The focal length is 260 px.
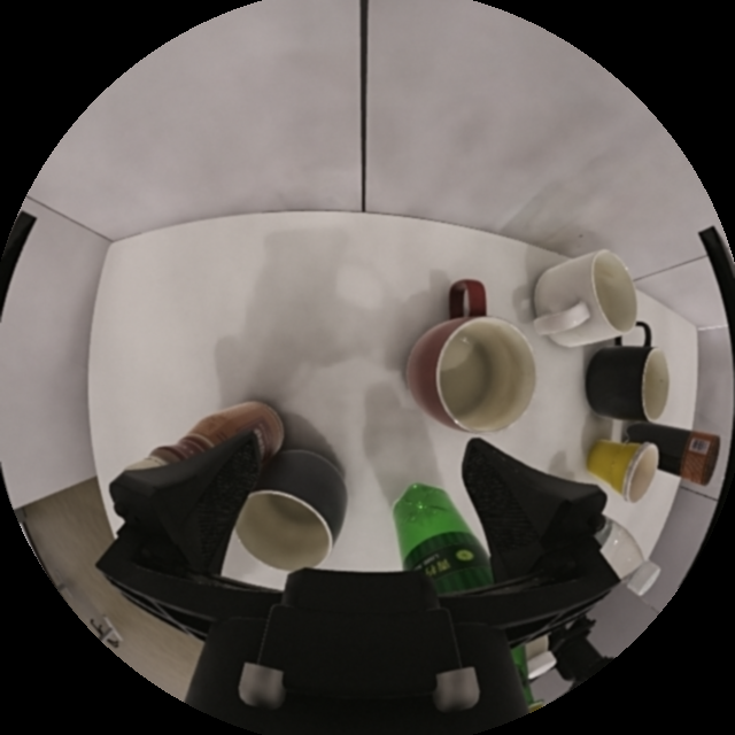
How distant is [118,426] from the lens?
0.796ft

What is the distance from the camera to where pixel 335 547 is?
24.6cm

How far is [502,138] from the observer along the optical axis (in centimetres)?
11.6

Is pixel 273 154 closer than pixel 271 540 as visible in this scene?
Yes

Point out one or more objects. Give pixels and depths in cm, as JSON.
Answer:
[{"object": "black cup", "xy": [624, 391], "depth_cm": 18.3}, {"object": "white mug", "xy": [575, 302], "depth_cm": 18.2}, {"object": "paper cup", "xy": [647, 466], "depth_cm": 17.6}, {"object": "red cup", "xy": [455, 378], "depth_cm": 24.2}]

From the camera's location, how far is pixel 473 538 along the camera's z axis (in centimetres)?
14.3

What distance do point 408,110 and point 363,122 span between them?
3.2 centimetres

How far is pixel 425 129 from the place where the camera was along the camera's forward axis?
0.12 metres

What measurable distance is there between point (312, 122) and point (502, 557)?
260 millimetres

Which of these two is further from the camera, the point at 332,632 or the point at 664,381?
the point at 664,381

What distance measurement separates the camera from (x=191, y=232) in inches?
9.60

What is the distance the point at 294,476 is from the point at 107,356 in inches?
13.16

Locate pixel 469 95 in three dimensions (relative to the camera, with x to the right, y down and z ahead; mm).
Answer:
(60, -162, 88)

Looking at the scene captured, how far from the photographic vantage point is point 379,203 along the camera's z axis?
229 mm

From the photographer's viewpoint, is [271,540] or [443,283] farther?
[443,283]

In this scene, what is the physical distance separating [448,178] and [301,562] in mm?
341

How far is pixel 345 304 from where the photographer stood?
246mm

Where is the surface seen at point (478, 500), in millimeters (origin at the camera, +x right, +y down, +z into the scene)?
(48, 58, 98)
